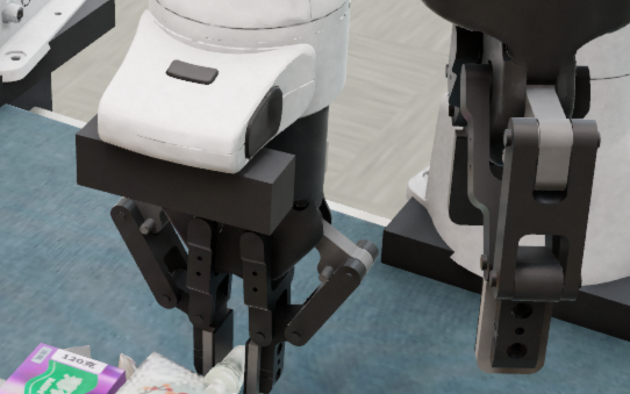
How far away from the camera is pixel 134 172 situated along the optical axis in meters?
0.698

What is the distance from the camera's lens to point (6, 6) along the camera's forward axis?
4.059 feet

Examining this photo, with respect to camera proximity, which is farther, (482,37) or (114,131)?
(114,131)

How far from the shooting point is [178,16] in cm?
69.5

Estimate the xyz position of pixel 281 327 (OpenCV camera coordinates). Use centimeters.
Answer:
(-1.6, 6.2, 80.2)

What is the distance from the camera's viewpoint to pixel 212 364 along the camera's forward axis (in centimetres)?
82.6

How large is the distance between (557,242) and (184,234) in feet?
0.974

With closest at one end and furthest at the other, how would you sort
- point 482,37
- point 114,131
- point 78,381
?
point 482,37 < point 114,131 < point 78,381

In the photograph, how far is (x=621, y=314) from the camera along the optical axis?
1.023 metres

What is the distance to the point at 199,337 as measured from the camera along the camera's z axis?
826 millimetres

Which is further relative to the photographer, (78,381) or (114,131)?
(78,381)

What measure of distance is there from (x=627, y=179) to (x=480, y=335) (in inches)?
19.06

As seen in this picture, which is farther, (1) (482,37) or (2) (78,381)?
(2) (78,381)

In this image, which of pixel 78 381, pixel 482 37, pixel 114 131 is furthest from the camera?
pixel 78 381

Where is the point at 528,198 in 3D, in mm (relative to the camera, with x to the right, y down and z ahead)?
(62, 0, 495)

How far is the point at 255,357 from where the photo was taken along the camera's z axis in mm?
813

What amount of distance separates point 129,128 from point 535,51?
221 millimetres

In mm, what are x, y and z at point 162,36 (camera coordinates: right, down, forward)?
(-64, -68, 702)

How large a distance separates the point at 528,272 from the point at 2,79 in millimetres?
783

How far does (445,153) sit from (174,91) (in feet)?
1.347

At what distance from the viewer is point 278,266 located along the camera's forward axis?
780mm

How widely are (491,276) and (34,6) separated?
843 millimetres

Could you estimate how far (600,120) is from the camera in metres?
0.987
